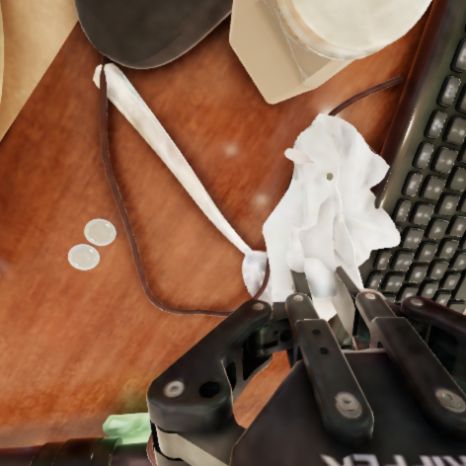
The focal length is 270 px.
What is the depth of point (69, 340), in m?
0.207
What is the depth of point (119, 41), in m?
0.132
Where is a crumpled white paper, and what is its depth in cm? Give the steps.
Location: (346, 230)
Edge pixels: (271, 283), (377, 154)
Apparent span = √((377 - 271)² + (283 - 154)²) = 167 px
True span ≈ 10.3 cm
Distance from the camera = focal length · true span / apparent span = 270 · 10.3 / 167 = 16.7 cm
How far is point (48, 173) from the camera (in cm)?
16.3
